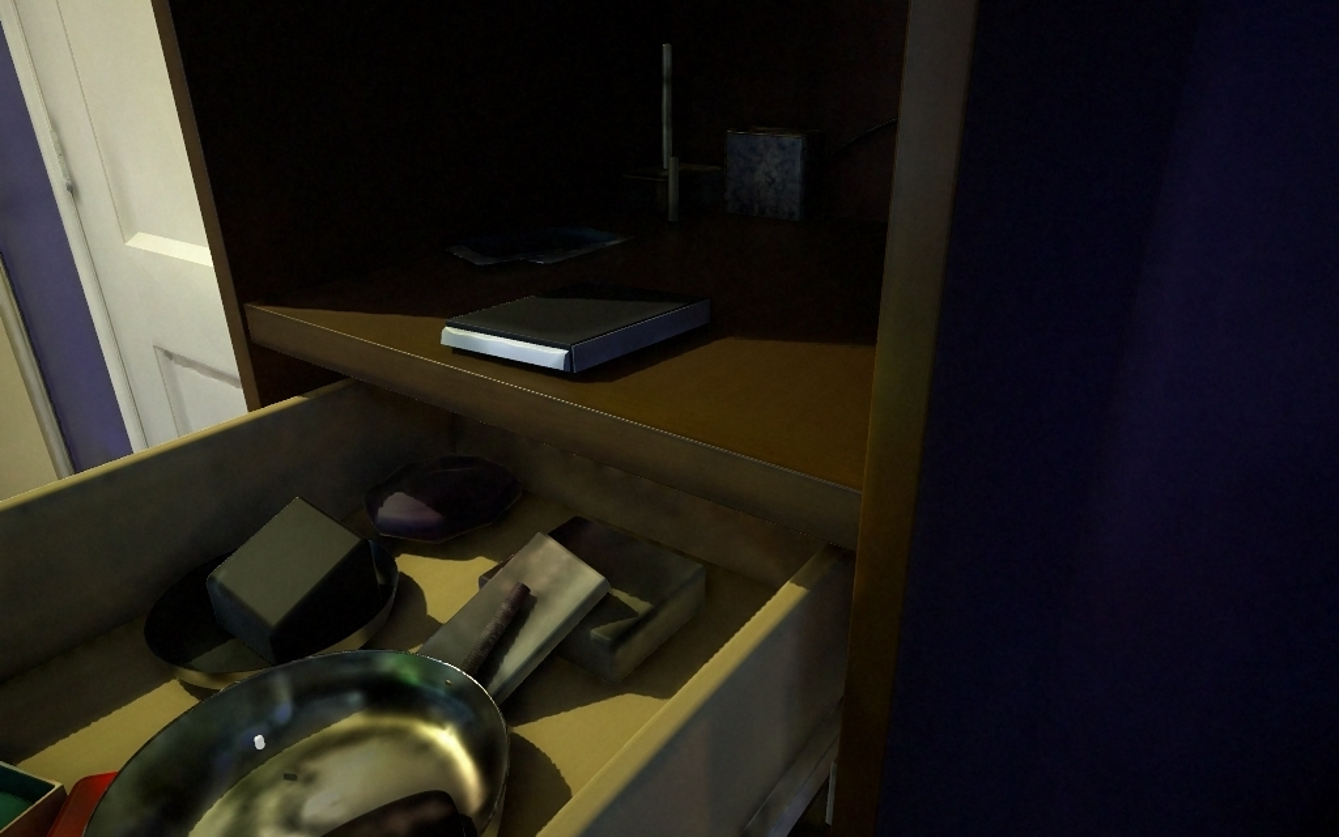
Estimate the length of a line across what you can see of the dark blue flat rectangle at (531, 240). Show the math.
Actual span ~ 8.5 cm
Edges: (469, 249), (601, 232)
Span in the image = sqrt((601 - 469)**2 + (249 - 232)**2) = 133 px
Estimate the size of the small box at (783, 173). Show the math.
Actual span ~ 7.3 cm
Edges: (724, 170), (823, 176)
Span in the image = sqrt((823 - 724)**2 + (176 - 170)**2) = 99 px
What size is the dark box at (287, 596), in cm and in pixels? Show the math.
Actual span ~ 6.5 cm
Edges: (240, 639), (359, 533)
Span in the image = sqrt((359 - 240)**2 + (639 - 533)**2) = 159 px
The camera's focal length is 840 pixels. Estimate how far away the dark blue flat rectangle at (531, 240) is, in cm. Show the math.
Depth = focal length * actual span / span in the image = 840 * 8.5 / 133 = 53.7 cm
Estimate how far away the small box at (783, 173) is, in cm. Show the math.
Depth = focal length * actual span / span in the image = 840 * 7.3 / 99 = 61.9 cm
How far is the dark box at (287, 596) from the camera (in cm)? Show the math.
Depth = focal length * actual span / span in the image = 840 * 6.5 / 159 = 34.3 cm
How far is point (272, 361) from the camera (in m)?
0.443
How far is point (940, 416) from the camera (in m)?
0.231
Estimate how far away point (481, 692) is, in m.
0.308
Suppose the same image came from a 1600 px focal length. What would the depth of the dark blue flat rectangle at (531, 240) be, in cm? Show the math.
Depth = focal length * actual span / span in the image = 1600 * 8.5 / 133 = 102.3 cm
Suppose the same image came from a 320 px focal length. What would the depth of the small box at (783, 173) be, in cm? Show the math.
Depth = focal length * actual span / span in the image = 320 * 7.3 / 99 = 23.6 cm
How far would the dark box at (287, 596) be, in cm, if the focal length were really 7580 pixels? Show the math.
Depth = focal length * actual span / span in the image = 7580 * 6.5 / 159 = 309.9 cm
